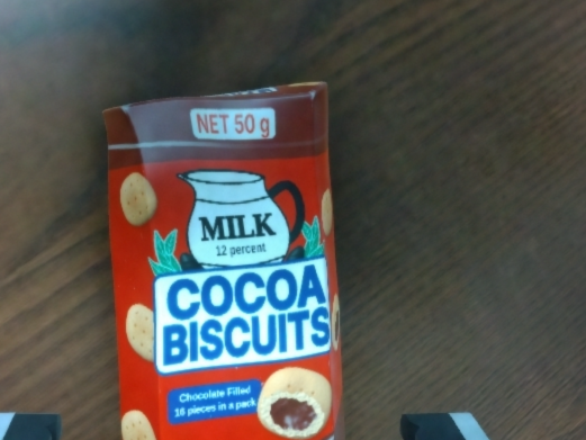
How far forward along the gripper's pointing direction does the red biscuit box at x=197, y=369 sit relative to the gripper's fingertips? (Unit: metres) 0.051
left or right for the point at x=376, y=287 right
In the direction the fingers point, how far is the point at x=159, y=398 ahead of the jaws? (Unit: metres) 0.046
How far away does the point at x=376, y=287 sit from the point where this was shot? (Unit: metres) 0.280
What's the horizontal offset of the point at x=159, y=398 from the tool tip in this view? (Unit: metres) Use signs: + is right. -0.019
How far to the left or right of where the gripper is pointing is the red biscuit box at x=197, y=369? (Unit: metres) Use signs: + is right. -0.008
